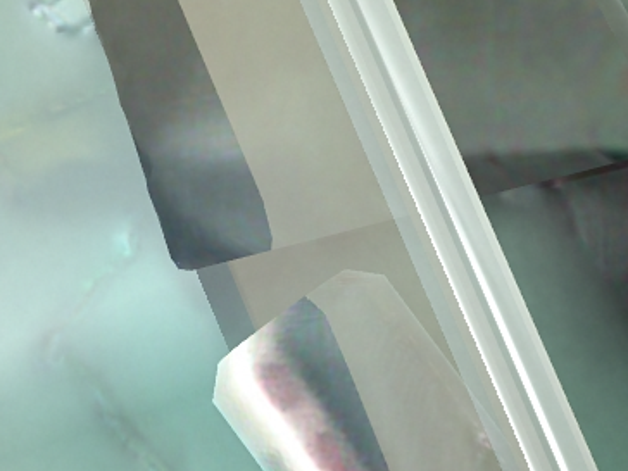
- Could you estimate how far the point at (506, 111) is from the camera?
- around 29.8 centimeters
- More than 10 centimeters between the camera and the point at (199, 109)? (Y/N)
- Y
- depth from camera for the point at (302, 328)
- around 28.3 centimeters
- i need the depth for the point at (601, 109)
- around 30.1 centimeters
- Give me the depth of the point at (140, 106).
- around 28.8 centimeters
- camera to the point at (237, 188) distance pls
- around 28.8 centimeters
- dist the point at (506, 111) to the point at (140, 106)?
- around 4.3 centimeters
